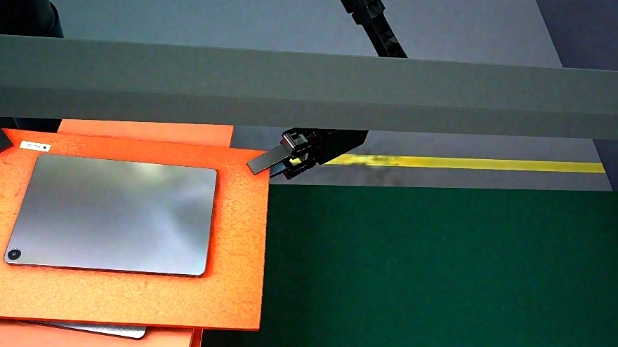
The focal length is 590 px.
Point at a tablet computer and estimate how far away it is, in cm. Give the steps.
Location: (135, 229)
Edge pixels: (20, 208), (211, 226)
Size in the image = sqrt((211 - 20)^2 + (226 - 208)^2) = 192 px
Real size: about 25.2 cm
Depth = focal length * real size / size in the image = 590 * 25.2 / 192 = 77.4 cm
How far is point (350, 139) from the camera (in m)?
0.977
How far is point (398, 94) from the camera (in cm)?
36.1
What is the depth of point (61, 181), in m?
0.820
